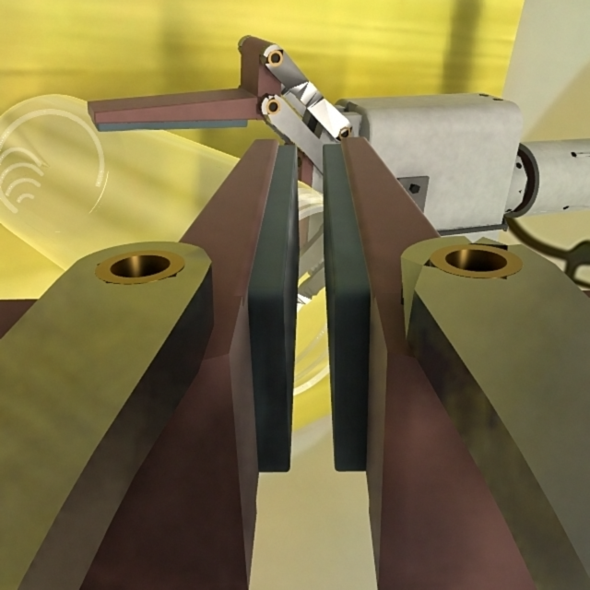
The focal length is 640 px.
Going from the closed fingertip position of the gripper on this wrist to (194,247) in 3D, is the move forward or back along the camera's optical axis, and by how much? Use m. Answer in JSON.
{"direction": "back", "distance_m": 0.062}

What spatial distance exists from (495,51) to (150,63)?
33.3cm

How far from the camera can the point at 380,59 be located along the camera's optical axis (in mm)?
447

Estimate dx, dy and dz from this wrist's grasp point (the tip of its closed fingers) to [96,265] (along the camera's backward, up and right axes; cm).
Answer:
(6.5, -1.3, -1.6)

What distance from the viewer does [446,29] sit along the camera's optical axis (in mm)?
486

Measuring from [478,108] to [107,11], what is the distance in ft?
0.592

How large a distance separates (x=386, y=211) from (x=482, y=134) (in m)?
0.247

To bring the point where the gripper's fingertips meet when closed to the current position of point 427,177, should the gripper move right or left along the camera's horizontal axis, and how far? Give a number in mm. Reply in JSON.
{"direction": "right", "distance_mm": 57}

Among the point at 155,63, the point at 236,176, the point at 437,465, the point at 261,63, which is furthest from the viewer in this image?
the point at 155,63

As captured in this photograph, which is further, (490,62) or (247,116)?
(490,62)

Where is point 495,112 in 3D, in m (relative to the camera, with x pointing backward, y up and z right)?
(-0.297, 0.084, 0.093)

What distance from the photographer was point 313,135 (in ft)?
0.881

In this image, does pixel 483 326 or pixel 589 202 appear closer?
pixel 483 326

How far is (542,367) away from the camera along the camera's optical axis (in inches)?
1.20

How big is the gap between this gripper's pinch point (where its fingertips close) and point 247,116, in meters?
0.162

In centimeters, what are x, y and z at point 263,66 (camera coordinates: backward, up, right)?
(-25.2, 9.0, -1.2)

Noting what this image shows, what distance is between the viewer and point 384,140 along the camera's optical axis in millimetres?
278

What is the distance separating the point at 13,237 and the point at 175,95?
0.117 metres

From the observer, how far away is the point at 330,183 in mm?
83

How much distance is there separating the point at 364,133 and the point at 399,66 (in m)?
0.214

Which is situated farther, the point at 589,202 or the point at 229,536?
the point at 589,202

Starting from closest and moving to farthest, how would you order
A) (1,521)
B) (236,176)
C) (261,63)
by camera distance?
(1,521) → (236,176) → (261,63)

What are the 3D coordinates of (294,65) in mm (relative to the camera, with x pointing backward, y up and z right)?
(-252, 90, 0)

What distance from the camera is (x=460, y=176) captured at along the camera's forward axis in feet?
0.989

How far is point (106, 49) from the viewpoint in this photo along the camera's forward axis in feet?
1.021

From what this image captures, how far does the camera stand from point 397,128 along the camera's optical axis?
10.95 inches

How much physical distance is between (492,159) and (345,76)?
162 millimetres
